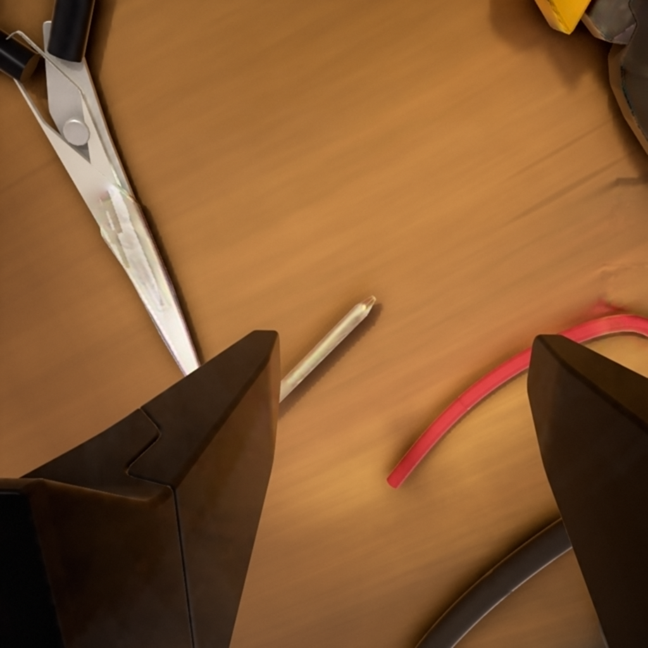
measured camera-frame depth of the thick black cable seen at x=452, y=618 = 23.0 centimeters
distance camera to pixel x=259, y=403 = 9.4 centimeters
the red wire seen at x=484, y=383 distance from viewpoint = 19.3 centimeters
